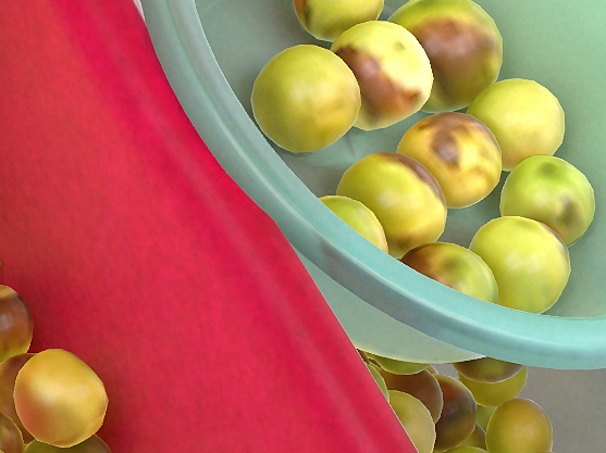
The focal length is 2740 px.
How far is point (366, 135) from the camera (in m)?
1.138
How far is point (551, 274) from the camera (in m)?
1.094
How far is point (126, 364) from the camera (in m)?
1.025
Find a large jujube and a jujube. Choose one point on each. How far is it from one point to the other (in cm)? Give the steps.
Large jujube: at (314, 91), depth ≈ 108.6 cm
Jujube: at (46, 397), depth ≈ 100.3 cm
Gap across the image ≈ 14.8 cm
Depth gap = 108.6 − 100.3 = 8.3 cm
Distance = √(gap across the image² + depth gap²) = √(14.8² + 8.3²) = 17.0 cm
